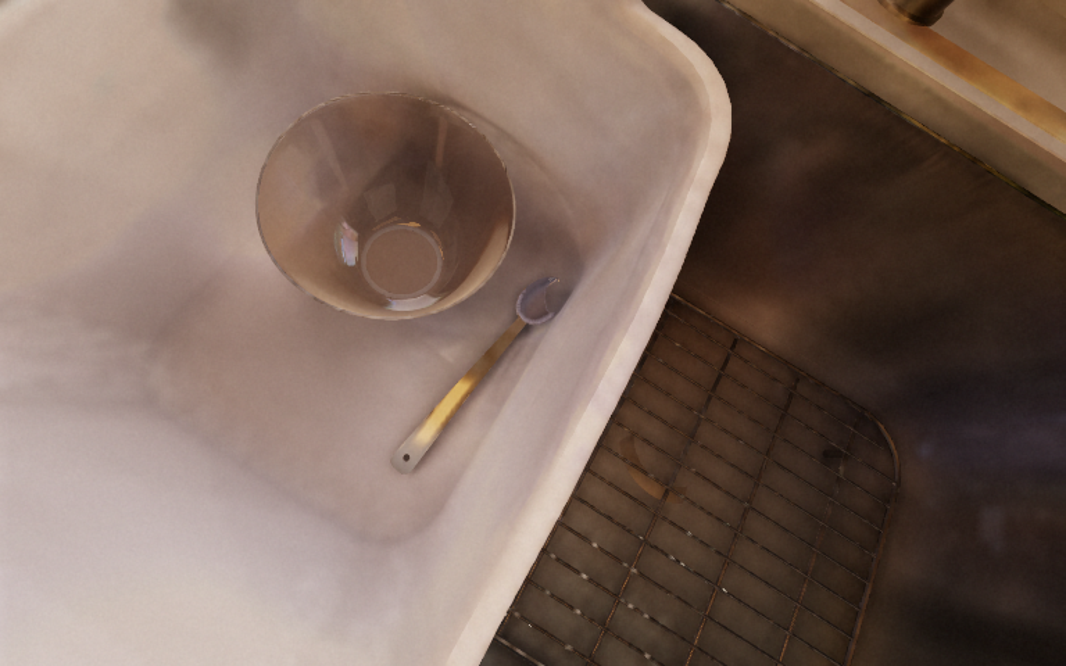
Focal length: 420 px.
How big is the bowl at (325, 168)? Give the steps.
True size ≈ 16.6 cm
Opposite edges: (255, 206), (515, 206)
Size in the image = 515 − 255 = 260 px
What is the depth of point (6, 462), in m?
0.18
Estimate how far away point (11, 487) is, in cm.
17.0
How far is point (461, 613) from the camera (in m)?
0.15
